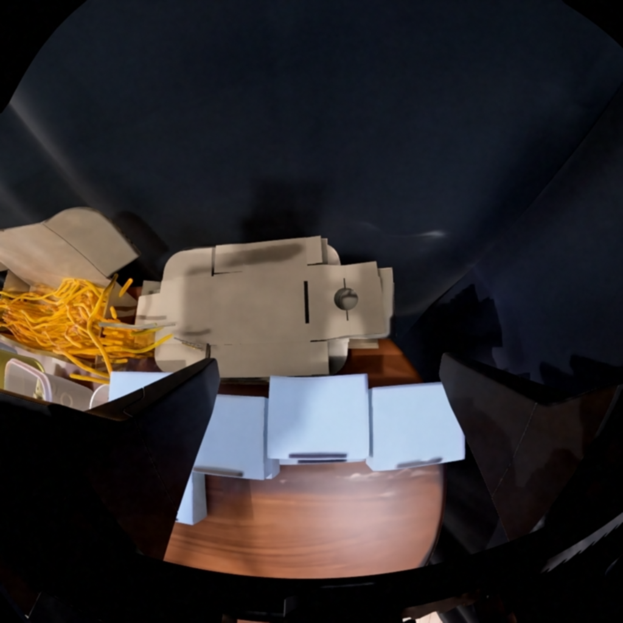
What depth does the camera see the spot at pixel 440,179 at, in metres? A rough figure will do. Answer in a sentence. The spot at pixel 440,179 sits 0.25 m from the camera.
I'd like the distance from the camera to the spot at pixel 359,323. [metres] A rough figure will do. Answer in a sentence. Seen from the camera, the spot at pixel 359,323 lies at a depth of 0.26 m.
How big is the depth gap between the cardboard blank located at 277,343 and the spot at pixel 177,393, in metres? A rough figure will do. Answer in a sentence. The depth of the cardboard blank located at 277,343 minus the depth of the spot at pixel 177,393 comes out to 0.18 m.
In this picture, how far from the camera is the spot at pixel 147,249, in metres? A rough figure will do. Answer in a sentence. Relative to the camera, the spot at pixel 147,249 sits at a depth of 0.36 m.
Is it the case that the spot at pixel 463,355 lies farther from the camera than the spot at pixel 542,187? yes
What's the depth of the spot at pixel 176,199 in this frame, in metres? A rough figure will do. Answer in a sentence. The camera is separated from the spot at pixel 176,199 by 0.27 m.
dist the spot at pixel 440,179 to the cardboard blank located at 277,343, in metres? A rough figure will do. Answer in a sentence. The real-world distance between the spot at pixel 440,179 and the cardboard blank located at 277,343 is approximately 0.22 m.
